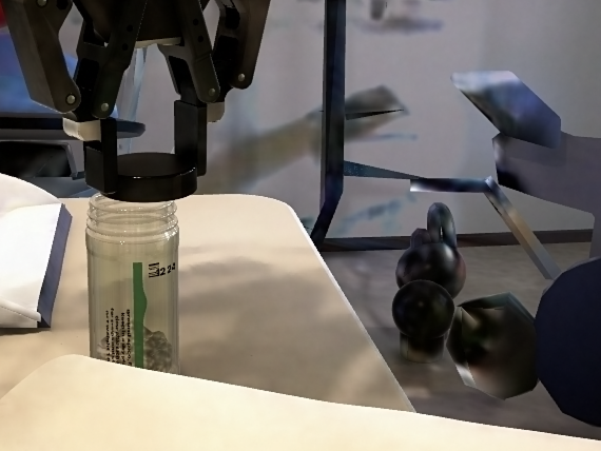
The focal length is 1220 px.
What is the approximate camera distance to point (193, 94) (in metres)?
0.62

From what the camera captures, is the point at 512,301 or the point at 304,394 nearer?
the point at 304,394

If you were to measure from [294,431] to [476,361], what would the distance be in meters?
2.09

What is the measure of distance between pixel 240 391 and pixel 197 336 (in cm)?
18.2

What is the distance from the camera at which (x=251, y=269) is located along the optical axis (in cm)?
82.8

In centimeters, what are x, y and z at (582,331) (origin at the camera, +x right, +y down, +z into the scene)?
(56.4, 21.2, 245.7)

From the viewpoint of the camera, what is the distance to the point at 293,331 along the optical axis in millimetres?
724

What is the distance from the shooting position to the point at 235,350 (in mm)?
695

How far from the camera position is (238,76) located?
623 mm

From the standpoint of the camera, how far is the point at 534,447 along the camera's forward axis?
0.48 metres

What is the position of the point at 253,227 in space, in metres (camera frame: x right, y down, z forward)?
(-0.035, 0.001, 0.919)

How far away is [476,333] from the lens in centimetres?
252.1

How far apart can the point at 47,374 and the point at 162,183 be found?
11.1 centimetres

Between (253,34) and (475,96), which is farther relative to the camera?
(475,96)

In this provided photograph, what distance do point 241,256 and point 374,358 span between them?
0.19 meters

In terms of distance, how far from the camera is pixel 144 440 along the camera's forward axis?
509mm

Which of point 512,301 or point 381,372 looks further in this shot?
point 512,301
